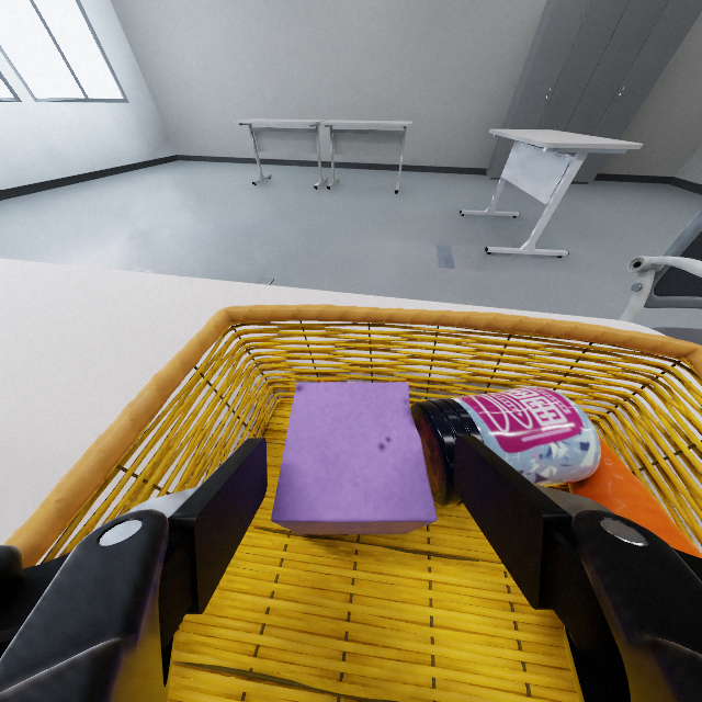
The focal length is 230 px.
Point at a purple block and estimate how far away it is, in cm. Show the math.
Position in the image: (333, 448)
Endpoints: (282, 458), (424, 457)
Size in pixels = √((424 − 282)² + (458 − 457)²) = 142 px
Real size ≈ 5.8 cm
Distance from the camera = focal length × real size / size in pixels = 230 × 5.8 / 142 = 9.4 cm
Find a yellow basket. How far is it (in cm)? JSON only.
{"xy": [244, 647], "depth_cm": 9.6}
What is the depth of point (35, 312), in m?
0.256
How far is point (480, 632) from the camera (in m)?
0.099
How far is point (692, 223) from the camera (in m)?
0.542
